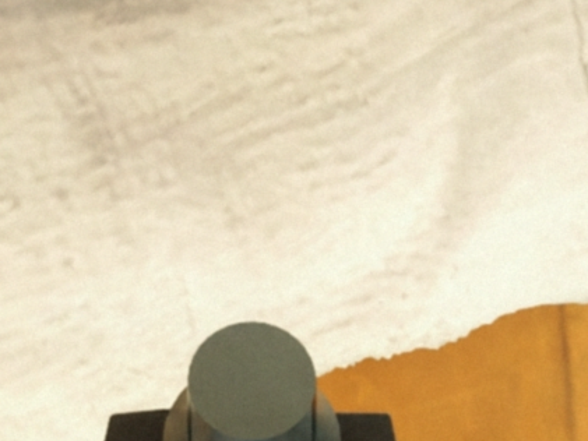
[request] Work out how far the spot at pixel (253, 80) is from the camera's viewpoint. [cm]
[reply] Around 30.4 cm.
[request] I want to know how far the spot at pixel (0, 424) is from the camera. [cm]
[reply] Roughly 34.0 cm from the viewpoint.
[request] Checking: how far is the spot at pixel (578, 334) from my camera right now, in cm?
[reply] The camera is 38.8 cm from the spot at pixel (578, 334).
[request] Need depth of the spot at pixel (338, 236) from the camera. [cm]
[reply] 32.7 cm or so.
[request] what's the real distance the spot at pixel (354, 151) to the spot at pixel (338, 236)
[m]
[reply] 0.020 m
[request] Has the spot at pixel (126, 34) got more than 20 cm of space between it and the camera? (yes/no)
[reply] yes
